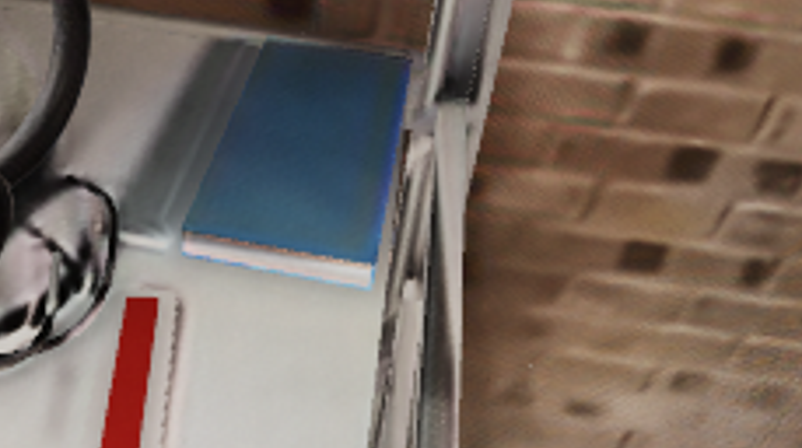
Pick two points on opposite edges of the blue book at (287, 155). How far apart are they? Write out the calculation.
Physical span ≈ 10.6 cm
Endpoints: (217, 143), (391, 175)
Span in the image = sqrt((391 - 217)^2 + (175 - 143)^2) = 177 px
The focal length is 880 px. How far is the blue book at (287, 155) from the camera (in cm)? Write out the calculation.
Depth = focal length * physical span / span in the image = 880 * 10.6 / 177 = 52.7 cm
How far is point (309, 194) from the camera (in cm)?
50.1
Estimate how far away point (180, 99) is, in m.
0.600
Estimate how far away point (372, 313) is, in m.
0.462
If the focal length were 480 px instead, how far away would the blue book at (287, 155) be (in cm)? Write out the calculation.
Depth = focal length * physical span / span in the image = 480 * 10.6 / 177 = 28.7 cm
